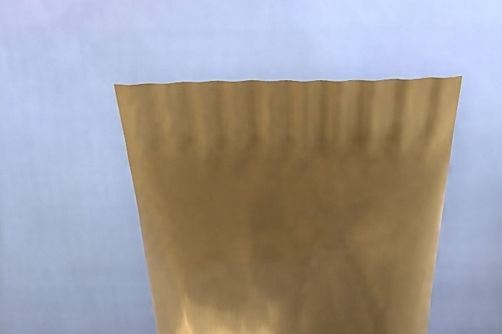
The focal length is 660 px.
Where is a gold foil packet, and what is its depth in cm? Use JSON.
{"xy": [260, 210], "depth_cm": 6.7}
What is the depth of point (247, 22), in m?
0.128
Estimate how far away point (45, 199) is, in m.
0.142
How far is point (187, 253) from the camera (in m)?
0.068
